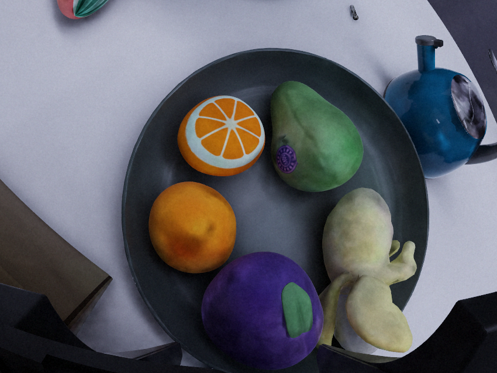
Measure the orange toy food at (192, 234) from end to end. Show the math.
Real size ≈ 5.5 cm
Edge pixels: (192, 181), (192, 272)
Size in the image = 272 - 181 = 91 px
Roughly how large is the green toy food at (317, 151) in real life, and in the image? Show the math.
Real size ≈ 6.9 cm
Edge pixels: (317, 93), (317, 191)
Size in the image = 191 - 93 = 98 px
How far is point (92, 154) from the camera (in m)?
0.20
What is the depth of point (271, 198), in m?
0.22
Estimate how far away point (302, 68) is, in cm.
22.8
